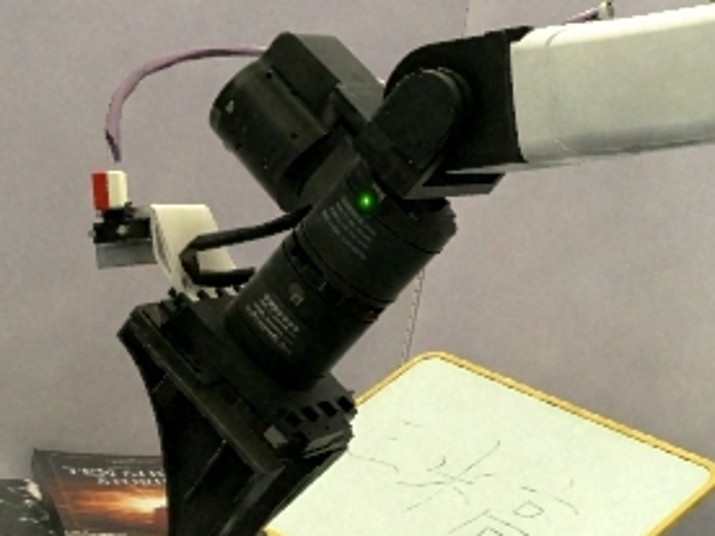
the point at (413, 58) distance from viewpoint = 0.87 metres
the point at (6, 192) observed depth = 1.48 metres
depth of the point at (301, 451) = 0.93 metres
